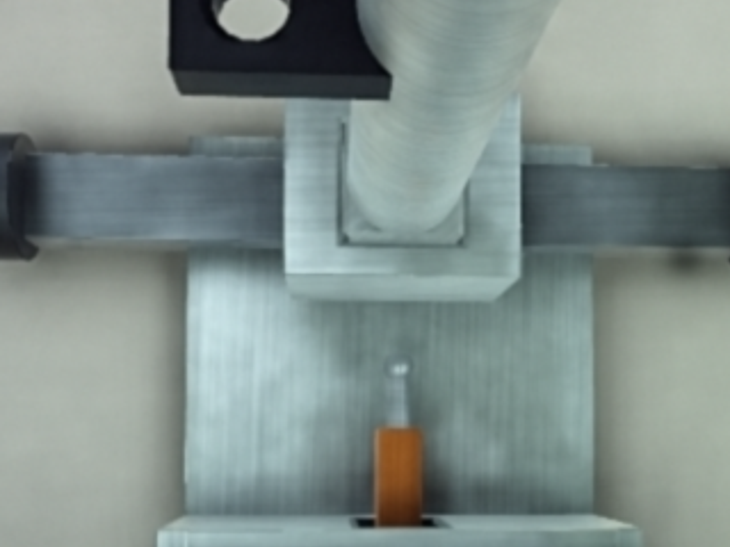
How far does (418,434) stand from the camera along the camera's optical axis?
0.610 feet

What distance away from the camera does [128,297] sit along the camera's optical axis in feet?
0.698

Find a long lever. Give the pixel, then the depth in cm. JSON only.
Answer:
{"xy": [393, 488], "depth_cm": 18.4}

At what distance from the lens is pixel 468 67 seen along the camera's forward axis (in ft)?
0.322

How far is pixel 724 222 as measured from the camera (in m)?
0.203

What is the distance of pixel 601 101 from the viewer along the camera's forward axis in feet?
0.730

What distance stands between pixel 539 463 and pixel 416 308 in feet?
0.128

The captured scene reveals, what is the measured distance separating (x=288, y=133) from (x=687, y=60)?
0.095 meters

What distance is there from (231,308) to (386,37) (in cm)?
11.2

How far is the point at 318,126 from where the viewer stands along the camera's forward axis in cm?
18.0

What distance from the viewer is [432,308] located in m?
0.206

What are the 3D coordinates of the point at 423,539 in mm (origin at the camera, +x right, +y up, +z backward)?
(9, -43, -165)

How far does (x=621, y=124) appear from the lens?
22.2 cm

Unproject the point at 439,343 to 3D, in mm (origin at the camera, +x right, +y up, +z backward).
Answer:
(15, -14, -205)
